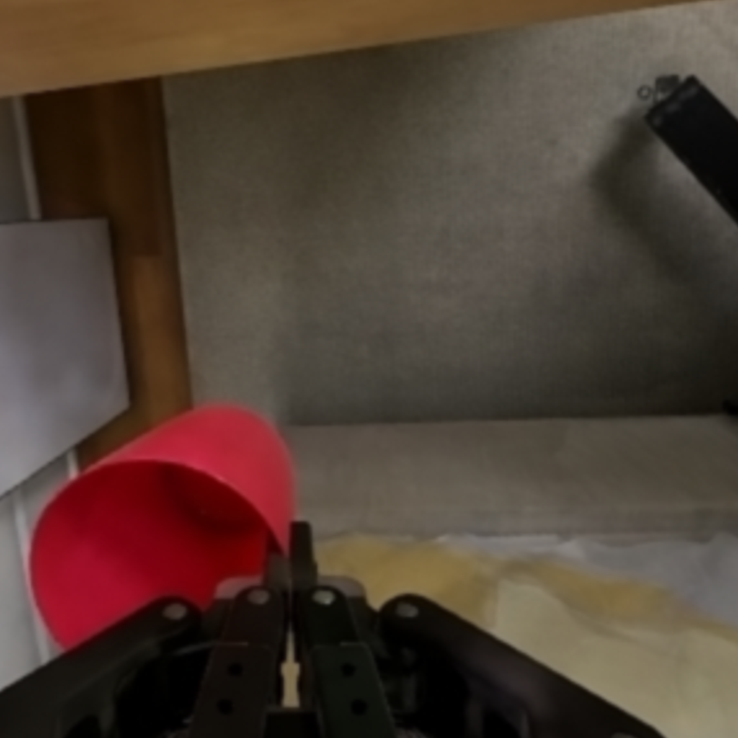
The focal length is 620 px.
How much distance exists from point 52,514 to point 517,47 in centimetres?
95.4

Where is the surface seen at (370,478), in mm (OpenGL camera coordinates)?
(-3, -124, -709)

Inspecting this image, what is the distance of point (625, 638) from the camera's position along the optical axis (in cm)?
50.7

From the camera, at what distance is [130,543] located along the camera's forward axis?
0.22 meters

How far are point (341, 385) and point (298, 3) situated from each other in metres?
0.75

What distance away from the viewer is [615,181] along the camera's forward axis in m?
0.97

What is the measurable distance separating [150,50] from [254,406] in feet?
2.43

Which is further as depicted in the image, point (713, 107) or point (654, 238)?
point (654, 238)

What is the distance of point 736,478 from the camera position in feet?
2.28

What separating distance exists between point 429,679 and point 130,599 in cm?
11.0

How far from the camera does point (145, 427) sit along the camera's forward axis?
3.622 ft

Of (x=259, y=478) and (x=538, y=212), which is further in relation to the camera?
(x=538, y=212)

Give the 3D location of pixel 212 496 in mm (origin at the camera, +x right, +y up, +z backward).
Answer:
(-65, -53, -249)

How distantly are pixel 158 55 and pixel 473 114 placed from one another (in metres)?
0.64

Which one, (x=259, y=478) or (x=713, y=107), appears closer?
(x=259, y=478)

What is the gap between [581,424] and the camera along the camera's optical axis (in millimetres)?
843

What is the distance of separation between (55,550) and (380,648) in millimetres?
106

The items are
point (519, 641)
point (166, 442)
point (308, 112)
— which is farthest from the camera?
point (308, 112)

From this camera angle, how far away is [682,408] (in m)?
1.05

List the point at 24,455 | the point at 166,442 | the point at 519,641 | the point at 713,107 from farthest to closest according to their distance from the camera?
the point at 713,107 > the point at 24,455 > the point at 519,641 > the point at 166,442

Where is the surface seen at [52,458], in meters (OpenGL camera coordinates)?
(-0.460, -0.130, -0.846)

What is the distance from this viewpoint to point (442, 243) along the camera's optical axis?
3.272 feet

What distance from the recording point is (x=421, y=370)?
1.05 metres
